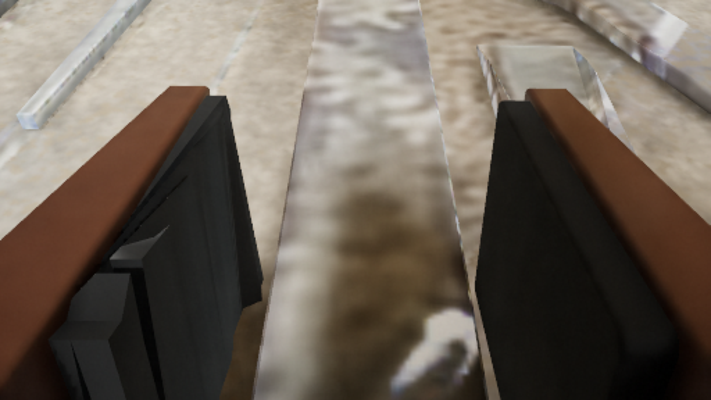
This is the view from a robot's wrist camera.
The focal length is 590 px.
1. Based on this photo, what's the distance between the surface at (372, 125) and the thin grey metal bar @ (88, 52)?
Roughly 10.3 cm.
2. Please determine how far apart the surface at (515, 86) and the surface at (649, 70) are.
Around 4.0 cm, point to point.
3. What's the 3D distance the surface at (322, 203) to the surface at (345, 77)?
I'd say 3.3 cm.
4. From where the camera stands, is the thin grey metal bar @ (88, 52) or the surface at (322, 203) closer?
The surface at (322, 203) is in front.
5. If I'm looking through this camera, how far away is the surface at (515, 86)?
About 15.5 cm from the camera.
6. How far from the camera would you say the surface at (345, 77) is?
Its depth is about 10.9 cm.
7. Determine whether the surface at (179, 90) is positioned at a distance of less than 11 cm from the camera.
Yes
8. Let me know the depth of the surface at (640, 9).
Roughly 17.6 cm from the viewpoint.
